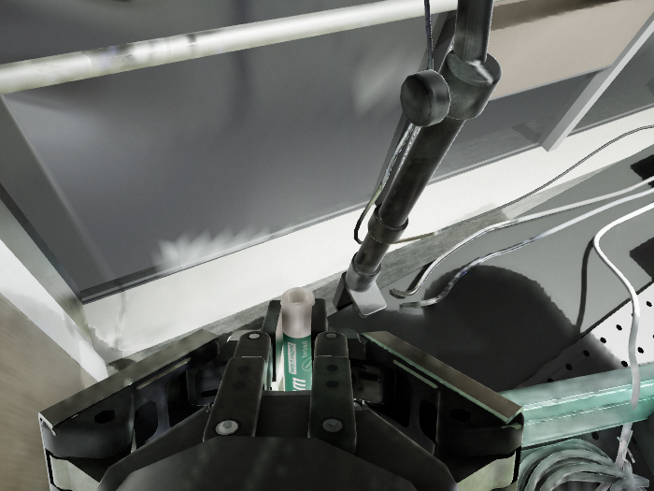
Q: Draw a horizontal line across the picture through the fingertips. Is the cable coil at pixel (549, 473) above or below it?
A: In the picture, the cable coil at pixel (549, 473) is below the fingertips.
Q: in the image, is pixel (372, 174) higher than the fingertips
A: Yes.
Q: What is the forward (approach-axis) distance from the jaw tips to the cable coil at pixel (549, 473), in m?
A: 0.094 m forward.
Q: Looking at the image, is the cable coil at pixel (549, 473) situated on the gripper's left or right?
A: Hmm, right.
